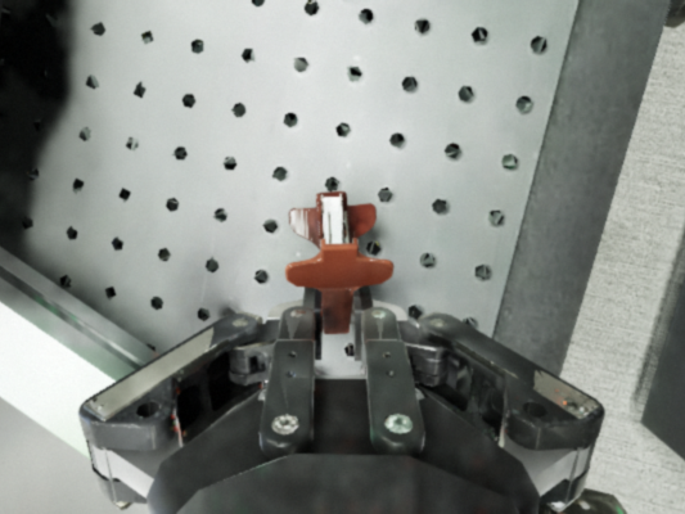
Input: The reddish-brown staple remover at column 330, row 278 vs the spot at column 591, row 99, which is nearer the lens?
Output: reddish-brown staple remover at column 330, row 278
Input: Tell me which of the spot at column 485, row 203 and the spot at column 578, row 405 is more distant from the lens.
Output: spot at column 485, row 203
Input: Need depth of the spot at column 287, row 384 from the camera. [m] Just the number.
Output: 0.115
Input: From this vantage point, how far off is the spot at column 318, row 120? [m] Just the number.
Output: 0.214
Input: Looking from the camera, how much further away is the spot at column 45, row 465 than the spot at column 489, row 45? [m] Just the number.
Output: 0.060
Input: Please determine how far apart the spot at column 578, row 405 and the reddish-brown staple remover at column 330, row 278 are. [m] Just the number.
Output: 0.085
